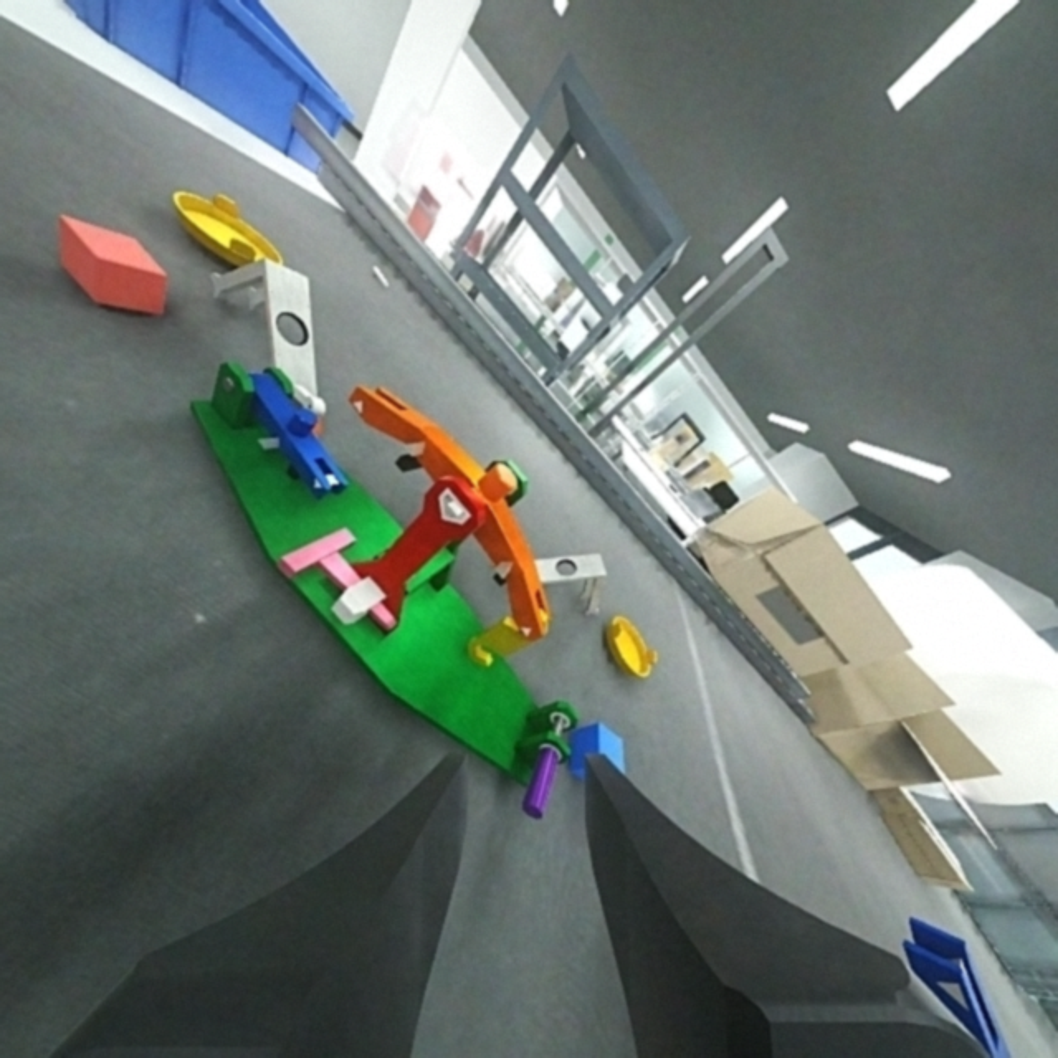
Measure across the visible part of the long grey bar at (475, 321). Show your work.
True span ≈ 201.4 cm
Opposite edges: (293, 110), (803, 699)
Span in pixels = √((803 − 293)² + (699 − 110)²) = 779 px
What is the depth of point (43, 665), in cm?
13.1
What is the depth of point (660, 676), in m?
0.520
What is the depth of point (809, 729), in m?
1.050
